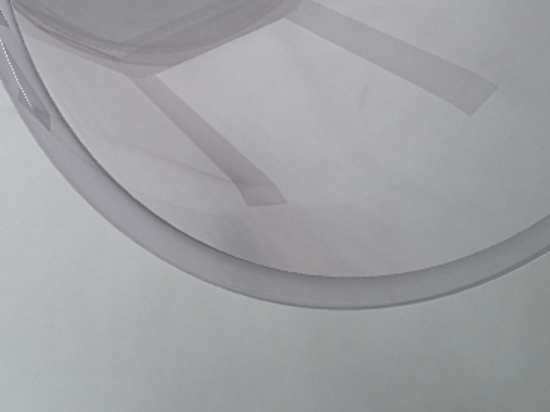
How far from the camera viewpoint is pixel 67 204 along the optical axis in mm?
209

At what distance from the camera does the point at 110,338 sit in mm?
220

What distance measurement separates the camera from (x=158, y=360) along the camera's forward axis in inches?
8.83

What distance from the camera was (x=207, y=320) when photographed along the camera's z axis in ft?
0.74

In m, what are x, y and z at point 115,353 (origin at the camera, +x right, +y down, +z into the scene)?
(-0.027, 0.025, 0.221)

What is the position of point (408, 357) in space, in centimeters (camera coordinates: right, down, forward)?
(2.4, 2.8, 24.5)

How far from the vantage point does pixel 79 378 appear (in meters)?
0.22

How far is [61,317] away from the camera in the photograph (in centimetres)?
21.5

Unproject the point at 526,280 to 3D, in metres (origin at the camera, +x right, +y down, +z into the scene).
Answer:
(0.047, 0.014, 0.250)

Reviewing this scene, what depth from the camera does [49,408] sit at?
0.718 feet

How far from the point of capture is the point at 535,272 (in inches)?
9.86

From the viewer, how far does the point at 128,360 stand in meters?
0.22
